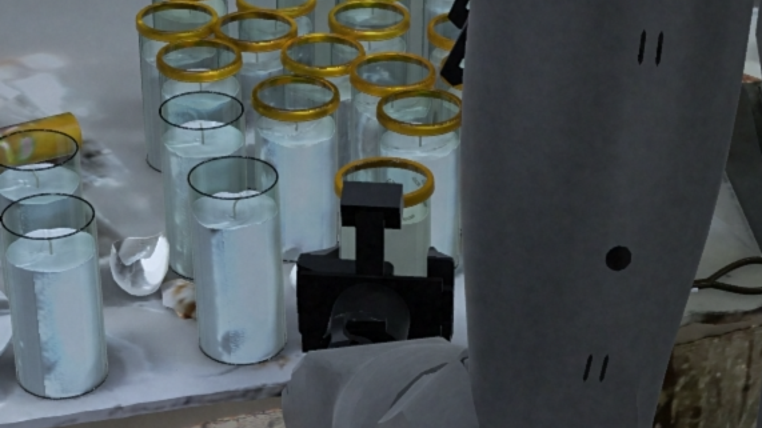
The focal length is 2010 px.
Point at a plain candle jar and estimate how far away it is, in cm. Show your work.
Location: (50, 227)
Edge pixels: (45, 193), (62, 399)
Apparent span = √((62 - 45)² + (399 - 193)²) = 207 px
Physical span ≈ 15.7 cm
Depth = focal length × physical span / apparent span = 2010 × 15.7 / 207 = 152.4 cm
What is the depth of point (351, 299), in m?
1.42
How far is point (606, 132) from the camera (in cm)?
77.5
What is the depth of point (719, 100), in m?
0.79
